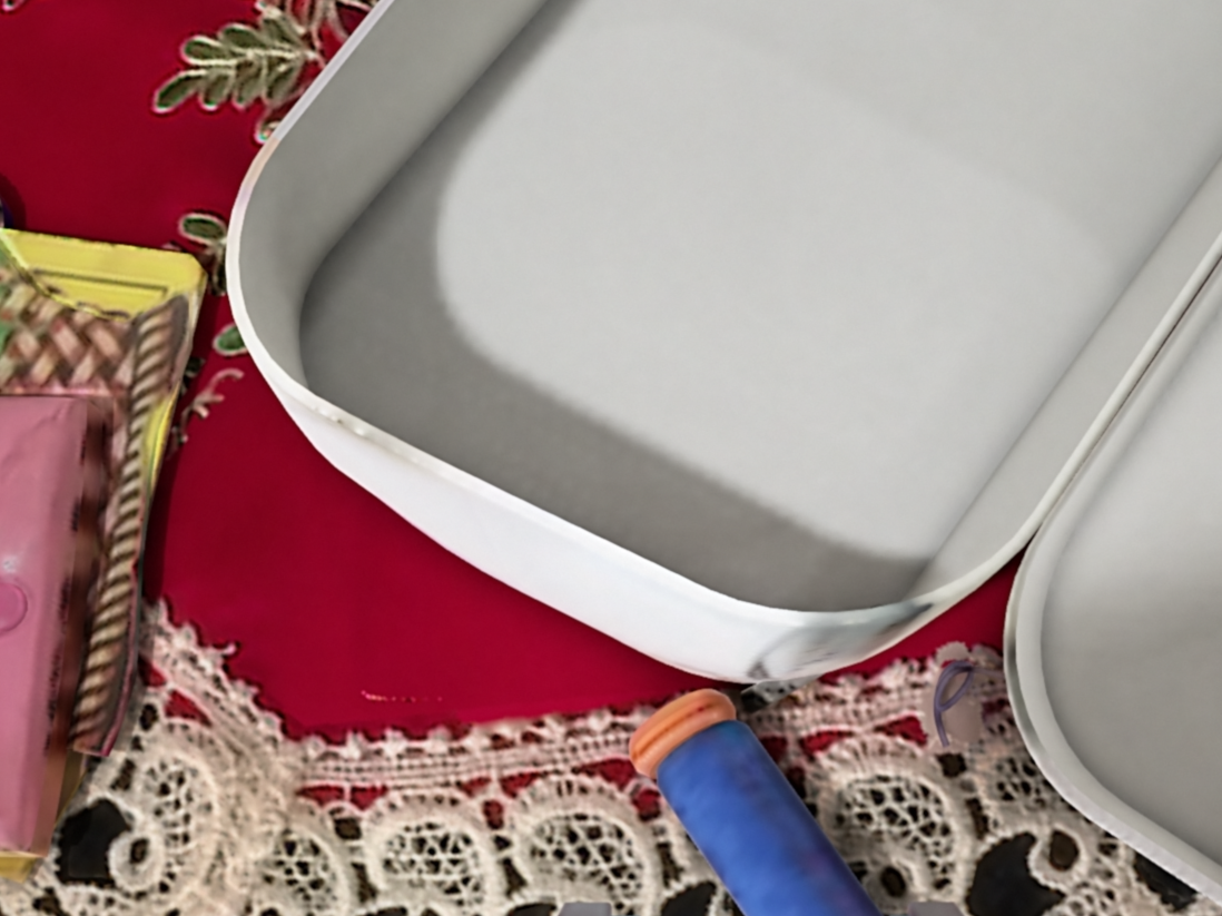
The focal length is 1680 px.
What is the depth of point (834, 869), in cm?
26.1
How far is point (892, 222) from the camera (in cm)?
30.1
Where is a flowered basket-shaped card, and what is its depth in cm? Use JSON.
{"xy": [60, 356], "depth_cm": 31.3}
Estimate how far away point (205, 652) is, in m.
0.301
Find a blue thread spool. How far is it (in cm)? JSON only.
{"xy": [683, 759], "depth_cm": 26.5}
